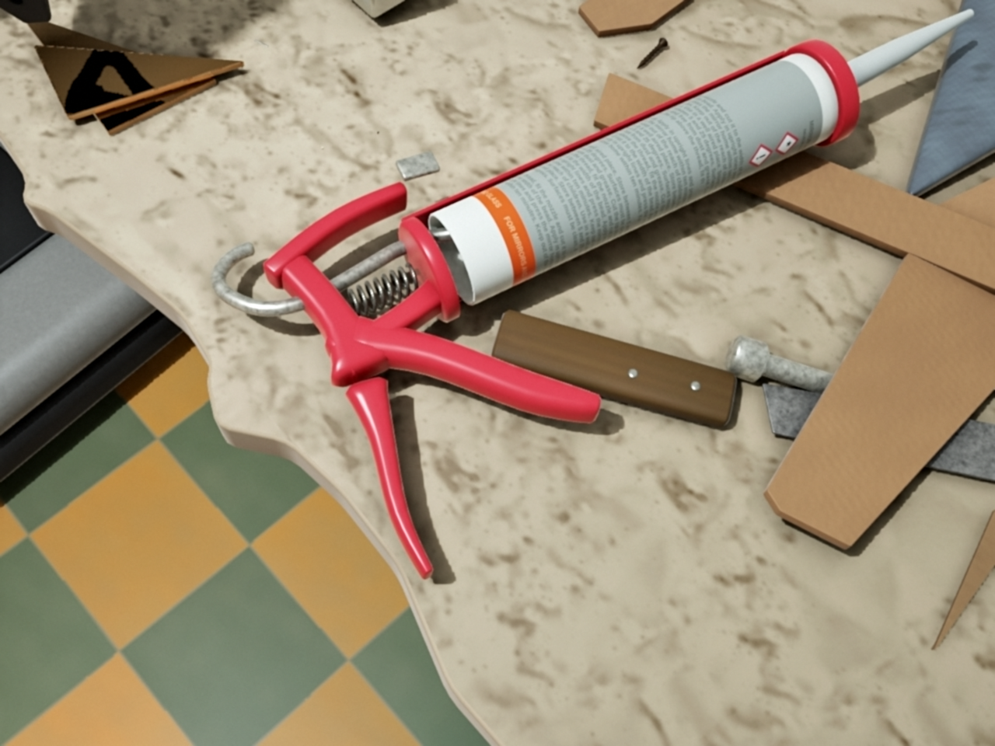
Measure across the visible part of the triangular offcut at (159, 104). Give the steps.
Real span ≈ 5.4 cm
Edges: (101, 124), (198, 92)
Apparent span = √((198 − 101)² + (124 − 92)²) = 102 px
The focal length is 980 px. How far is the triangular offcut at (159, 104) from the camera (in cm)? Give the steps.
Distance = focal length × real span ÷ apparent span = 980 × 5.4 ÷ 102 = 51.9 cm
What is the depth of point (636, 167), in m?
0.465
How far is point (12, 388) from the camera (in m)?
1.161
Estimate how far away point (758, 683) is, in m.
0.419
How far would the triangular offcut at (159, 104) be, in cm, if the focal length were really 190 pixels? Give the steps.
Distance = focal length × real span ÷ apparent span = 190 × 5.4 ÷ 102 = 10.1 cm
